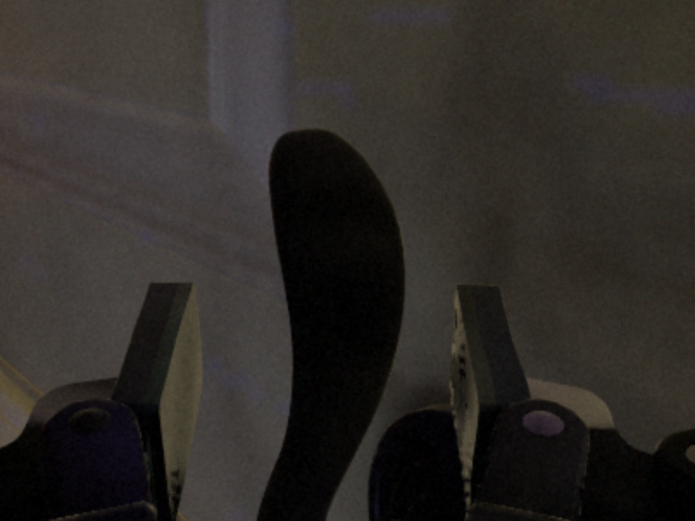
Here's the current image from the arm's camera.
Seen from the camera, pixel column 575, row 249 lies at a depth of 7.6 in.
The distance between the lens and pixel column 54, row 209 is 16.4 in.
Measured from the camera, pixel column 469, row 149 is 8.3 in away.
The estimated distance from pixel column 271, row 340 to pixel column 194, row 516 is 3.9 in.
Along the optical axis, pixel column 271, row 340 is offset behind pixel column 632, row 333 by 4.2 in.
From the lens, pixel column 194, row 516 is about 13.9 in away.
